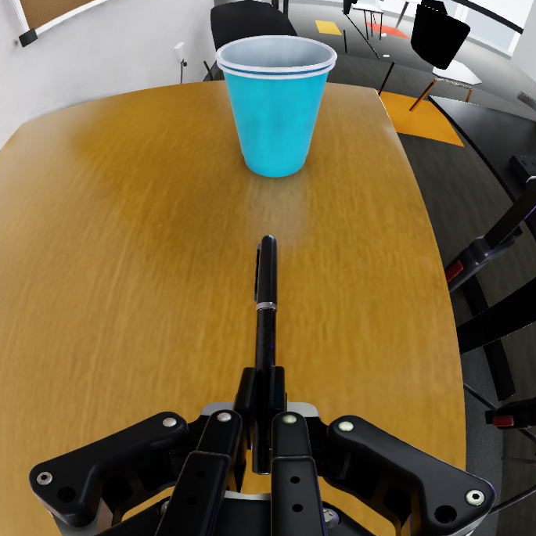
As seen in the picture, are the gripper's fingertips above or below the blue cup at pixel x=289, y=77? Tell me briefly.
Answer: The gripper's fingertips appear below the blue cup at pixel x=289, y=77 in the picture.
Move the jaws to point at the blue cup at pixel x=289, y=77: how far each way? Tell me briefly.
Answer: It needs 1.4 centimetres right and 18.1 centimetres up.
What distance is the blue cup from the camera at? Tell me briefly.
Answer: Somewhere near 16.3 centimetres.
